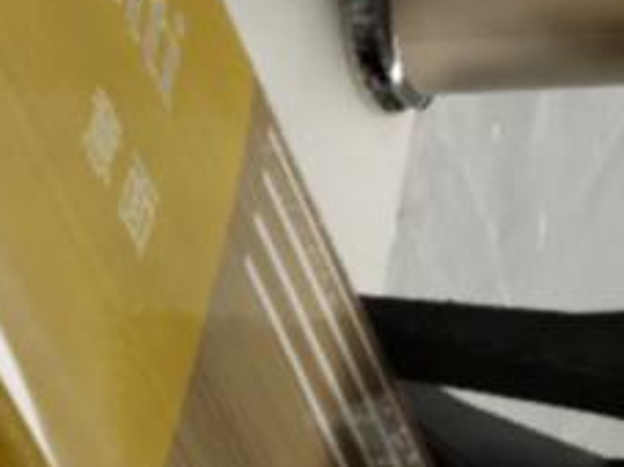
<question>Can you tell me whether point (81, 226) or point (460, 336) is closer to the camera?</question>
<answer>point (81, 226)</answer>
<question>Is point (196, 427) located more distant from the camera compared to point (490, 105)? (yes/no)</question>
<answer>no</answer>
<question>Which of point (254, 243) and point (386, 245) is the camera farther from?</question>
<answer>point (386, 245)</answer>
<question>Depth estimate for point (28, 276), please. I need it in millimeters. Leave out the unit.</question>
<answer>440</answer>
